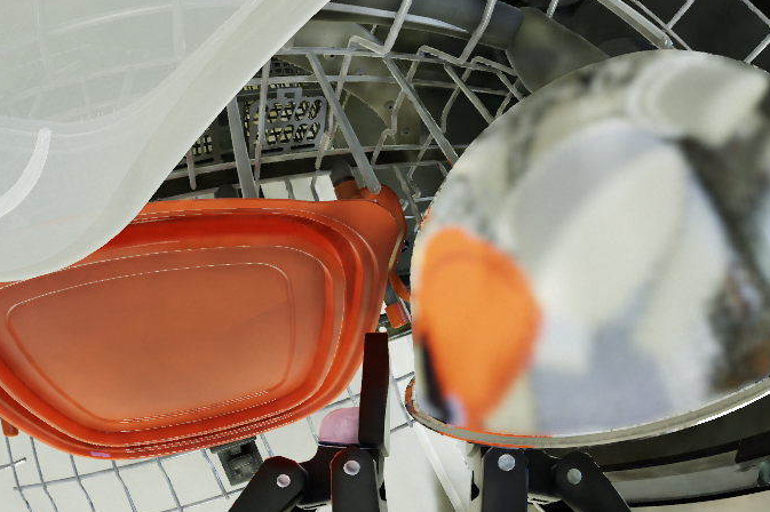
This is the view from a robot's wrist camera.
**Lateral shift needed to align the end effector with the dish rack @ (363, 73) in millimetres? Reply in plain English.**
37 millimeters to the left, roughly.

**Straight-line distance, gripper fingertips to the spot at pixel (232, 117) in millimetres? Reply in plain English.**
About 105 millimeters straight-line.

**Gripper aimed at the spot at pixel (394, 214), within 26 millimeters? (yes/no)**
no

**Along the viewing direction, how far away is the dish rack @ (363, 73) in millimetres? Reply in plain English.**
Approximately 200 millimeters.

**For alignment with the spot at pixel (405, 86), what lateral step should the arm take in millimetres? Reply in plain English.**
Should be 8 millimeters to the left.

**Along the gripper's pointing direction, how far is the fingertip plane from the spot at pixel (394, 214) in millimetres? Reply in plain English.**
Looks like 133 millimeters.

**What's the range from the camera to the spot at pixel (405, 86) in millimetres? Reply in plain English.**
Approximately 152 millimeters.

